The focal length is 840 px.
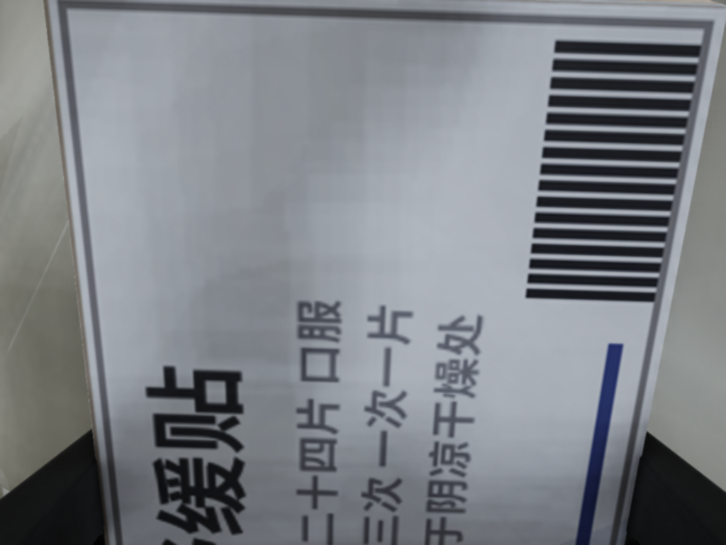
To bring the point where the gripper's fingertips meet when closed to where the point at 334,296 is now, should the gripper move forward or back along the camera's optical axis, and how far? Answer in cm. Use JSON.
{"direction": "back", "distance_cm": 2.5}

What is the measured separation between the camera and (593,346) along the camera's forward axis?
0.293ft

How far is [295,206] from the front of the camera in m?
0.084

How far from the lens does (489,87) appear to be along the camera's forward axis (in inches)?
3.10

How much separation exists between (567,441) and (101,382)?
5.2cm

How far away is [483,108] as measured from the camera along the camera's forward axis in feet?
0.261

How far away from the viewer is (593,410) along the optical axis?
0.303ft

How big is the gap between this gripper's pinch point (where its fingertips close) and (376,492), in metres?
0.015

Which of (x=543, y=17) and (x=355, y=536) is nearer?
(x=543, y=17)

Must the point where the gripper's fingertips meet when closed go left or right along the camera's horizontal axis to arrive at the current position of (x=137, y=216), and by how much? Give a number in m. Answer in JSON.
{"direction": "left", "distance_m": 0.023}

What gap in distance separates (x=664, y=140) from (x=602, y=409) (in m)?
0.030

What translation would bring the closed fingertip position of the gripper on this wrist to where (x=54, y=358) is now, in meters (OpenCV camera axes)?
(-0.062, -0.007, 0.055)

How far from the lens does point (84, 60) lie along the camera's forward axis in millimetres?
78

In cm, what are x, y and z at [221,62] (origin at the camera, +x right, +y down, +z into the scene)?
(-1.3, -1.9, 7.8)

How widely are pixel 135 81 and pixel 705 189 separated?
114 millimetres

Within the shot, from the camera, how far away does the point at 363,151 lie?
0.081 m

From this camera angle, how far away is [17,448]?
17.4 cm

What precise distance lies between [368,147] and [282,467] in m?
0.038

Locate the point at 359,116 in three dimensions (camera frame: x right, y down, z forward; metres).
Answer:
(0.000, -0.015, 0.080)

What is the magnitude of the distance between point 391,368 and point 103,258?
32mm

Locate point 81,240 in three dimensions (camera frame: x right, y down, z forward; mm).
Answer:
(-28, -3, 85)

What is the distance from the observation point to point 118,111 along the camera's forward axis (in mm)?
80

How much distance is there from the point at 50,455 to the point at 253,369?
10.3 cm

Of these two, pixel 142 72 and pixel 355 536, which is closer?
pixel 142 72
